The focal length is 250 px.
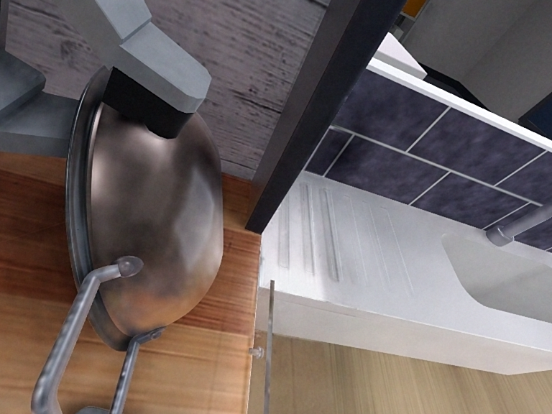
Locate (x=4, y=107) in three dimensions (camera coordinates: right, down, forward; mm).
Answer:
(-65, -24, 56)

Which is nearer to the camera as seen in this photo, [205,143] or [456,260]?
[205,143]

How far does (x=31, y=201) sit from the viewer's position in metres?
0.125

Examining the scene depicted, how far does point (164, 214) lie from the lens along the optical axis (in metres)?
0.060

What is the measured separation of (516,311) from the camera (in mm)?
320

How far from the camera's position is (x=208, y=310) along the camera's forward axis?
12.7 cm

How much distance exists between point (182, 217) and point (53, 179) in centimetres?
12.9

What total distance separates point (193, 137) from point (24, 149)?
0.042m

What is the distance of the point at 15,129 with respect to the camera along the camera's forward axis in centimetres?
5.9

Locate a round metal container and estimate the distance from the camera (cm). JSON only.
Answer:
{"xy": [138, 246], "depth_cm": 5.7}

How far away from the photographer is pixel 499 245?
278 mm

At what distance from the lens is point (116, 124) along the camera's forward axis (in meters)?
0.058

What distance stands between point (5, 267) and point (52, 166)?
0.064 meters

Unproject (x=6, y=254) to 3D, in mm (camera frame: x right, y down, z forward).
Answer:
(-124, 22, 107)

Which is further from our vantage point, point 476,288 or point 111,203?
point 476,288

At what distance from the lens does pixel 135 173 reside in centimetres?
5.7

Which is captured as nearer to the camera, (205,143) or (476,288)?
(205,143)

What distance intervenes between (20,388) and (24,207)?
0.084 meters
